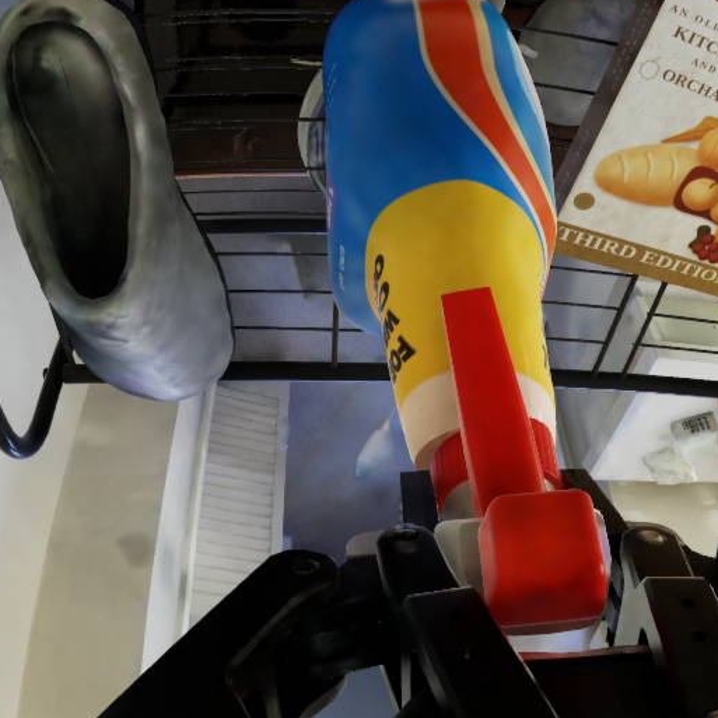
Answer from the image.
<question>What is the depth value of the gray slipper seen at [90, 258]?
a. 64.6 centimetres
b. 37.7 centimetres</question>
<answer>b</answer>
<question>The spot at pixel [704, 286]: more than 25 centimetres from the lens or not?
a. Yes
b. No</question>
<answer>a</answer>
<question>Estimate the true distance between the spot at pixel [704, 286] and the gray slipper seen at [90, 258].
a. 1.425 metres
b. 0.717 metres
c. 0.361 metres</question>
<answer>c</answer>
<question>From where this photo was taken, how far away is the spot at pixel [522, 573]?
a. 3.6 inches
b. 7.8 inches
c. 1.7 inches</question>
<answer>a</answer>
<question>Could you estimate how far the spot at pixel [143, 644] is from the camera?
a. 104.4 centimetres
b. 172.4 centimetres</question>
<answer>a</answer>
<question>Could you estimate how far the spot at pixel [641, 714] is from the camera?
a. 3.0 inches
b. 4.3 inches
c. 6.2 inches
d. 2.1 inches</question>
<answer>a</answer>
